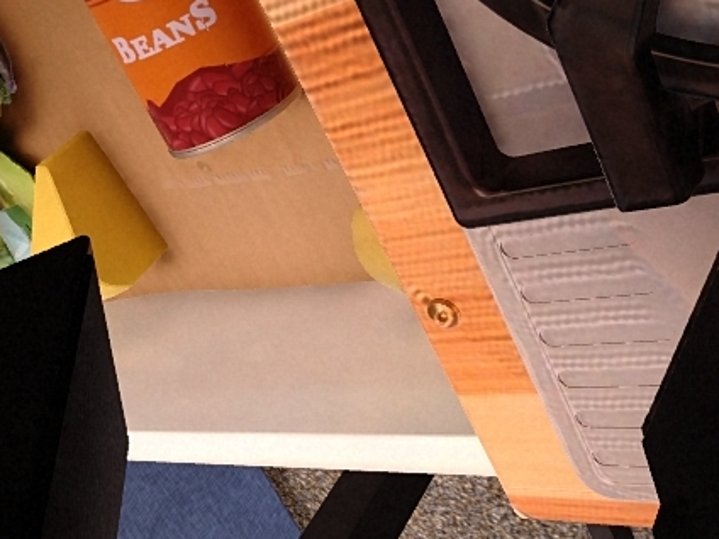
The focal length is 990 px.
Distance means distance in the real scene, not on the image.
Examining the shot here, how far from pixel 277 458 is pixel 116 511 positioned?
20.2 cm

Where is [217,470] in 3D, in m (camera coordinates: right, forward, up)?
(-0.169, 1.167, -0.240)

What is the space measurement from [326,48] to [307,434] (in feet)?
0.42

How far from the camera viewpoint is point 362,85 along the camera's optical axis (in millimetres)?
181

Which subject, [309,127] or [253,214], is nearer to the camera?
[309,127]

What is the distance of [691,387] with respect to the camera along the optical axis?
0.09 m

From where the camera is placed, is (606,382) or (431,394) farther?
(431,394)

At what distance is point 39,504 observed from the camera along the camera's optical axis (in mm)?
64

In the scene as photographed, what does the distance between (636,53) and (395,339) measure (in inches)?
7.29

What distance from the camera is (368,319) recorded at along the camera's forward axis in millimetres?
318

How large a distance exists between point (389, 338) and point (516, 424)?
9.1 cm

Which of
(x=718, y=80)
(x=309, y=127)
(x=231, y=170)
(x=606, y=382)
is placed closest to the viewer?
(x=718, y=80)

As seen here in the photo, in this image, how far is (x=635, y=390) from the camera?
0.18m

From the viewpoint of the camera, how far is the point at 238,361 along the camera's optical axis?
0.33 meters

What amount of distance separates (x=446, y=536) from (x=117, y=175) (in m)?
0.90

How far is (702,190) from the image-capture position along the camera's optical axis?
0.14m

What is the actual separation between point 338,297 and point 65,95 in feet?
0.44

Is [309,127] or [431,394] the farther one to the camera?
[309,127]

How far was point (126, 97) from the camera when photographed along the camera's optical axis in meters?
0.35

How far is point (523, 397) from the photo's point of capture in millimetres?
210

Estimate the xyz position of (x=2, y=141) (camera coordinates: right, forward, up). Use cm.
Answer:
(-15.0, 40.5, 5.4)

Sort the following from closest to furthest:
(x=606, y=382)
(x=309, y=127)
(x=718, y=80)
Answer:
1. (x=718, y=80)
2. (x=606, y=382)
3. (x=309, y=127)

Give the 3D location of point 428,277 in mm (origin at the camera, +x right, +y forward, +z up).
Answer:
(14, 202, -2)
